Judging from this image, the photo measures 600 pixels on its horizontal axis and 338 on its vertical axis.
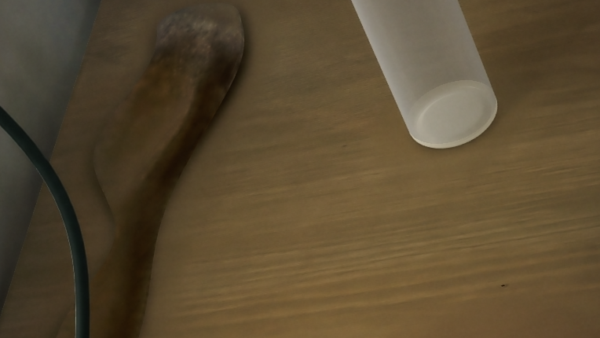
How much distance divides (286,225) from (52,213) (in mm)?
163

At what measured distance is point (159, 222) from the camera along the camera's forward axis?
3.205ft

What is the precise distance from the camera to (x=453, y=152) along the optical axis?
931 mm

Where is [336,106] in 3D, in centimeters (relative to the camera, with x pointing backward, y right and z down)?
(-99.7, 2.1, -3.6)

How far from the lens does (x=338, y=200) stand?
936 mm

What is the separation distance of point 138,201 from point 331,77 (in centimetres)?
13.6

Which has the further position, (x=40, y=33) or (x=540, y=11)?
(x=40, y=33)

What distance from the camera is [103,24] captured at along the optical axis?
1.155 m

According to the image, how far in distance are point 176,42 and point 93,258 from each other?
179 millimetres

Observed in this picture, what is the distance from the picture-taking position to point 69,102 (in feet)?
3.612

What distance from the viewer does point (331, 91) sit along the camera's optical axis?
3.313 ft

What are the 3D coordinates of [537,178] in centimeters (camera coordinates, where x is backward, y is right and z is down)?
(-89.2, 12.3, 0.5)

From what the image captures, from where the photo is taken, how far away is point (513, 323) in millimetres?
825

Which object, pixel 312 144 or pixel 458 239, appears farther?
pixel 312 144

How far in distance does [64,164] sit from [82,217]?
0.057 meters

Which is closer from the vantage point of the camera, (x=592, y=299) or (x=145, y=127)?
(x=592, y=299)

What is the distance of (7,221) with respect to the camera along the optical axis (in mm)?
1027
